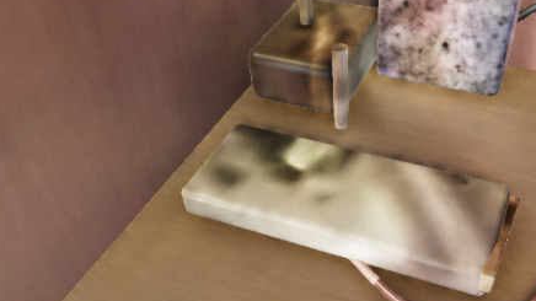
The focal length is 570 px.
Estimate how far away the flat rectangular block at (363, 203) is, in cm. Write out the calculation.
Actual span: about 13.0 cm
Edges: (207, 158), (505, 244)
Span in pixels = sqrt((505 - 207)^2 + (244 - 158)^2) = 310 px
Distance from the camera = focal length * actual span / span in pixels = 570 * 13.0 / 310 = 23.9 cm
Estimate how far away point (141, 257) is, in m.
0.235
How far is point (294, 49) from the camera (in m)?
0.288
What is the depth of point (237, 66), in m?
0.305
